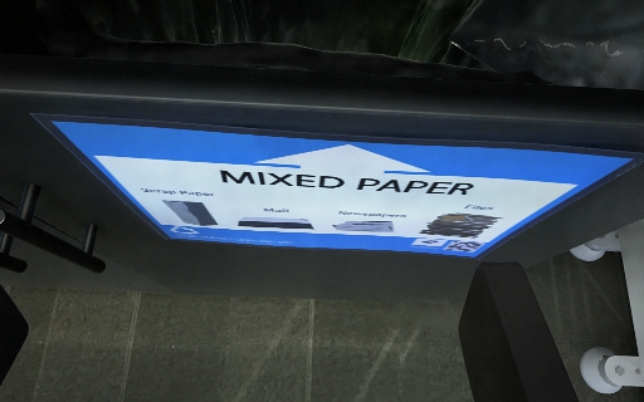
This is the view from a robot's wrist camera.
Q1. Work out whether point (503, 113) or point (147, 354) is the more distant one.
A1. Point (147, 354).

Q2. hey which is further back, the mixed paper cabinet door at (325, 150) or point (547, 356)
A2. The mixed paper cabinet door at (325, 150).

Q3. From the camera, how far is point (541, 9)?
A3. 24.9 cm.

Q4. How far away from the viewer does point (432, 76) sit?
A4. 24.7 cm.

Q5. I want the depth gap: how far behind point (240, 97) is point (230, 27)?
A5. 37.5 cm.

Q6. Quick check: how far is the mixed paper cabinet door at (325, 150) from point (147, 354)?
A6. 70.9 cm.

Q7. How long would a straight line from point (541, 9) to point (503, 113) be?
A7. 8.5 cm.

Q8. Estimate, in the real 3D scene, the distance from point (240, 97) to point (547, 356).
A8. 16.6 cm.

